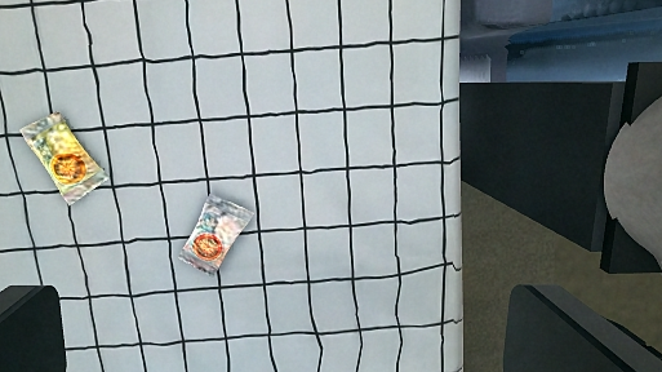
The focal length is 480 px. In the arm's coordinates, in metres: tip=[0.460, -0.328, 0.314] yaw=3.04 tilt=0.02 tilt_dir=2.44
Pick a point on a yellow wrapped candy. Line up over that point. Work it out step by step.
Yellow wrapped candy: pixel (50, 140)
Spot straight below the gripper: (284, 142)
Error right in the image: about -0.179 m
Error up in the image: about 0.003 m
Image right, in the arm's axes = (cos(yaw), sin(yaw)) = (cos(3.04), sin(3.04)) = (-0.995, 0.101)
Image up, in the arm's axes = (-sin(yaw), cos(yaw)) = (-0.101, -0.995)
Move = error right * image right + error up * image up = -0.179 * (-0.995, 0.101) + 0.003 * (-0.101, -0.995) = (0.178, -0.021) m
Goal = tip + move = (0.460, -0.328) + (0.178, -0.021) = (0.638, -0.349) m
Distance to move = sqrt(0.178^2 + (-0.021)^2) = 0.179 m
Already lined up (within 0.02 m)? 0.179 >= 0.02, so no
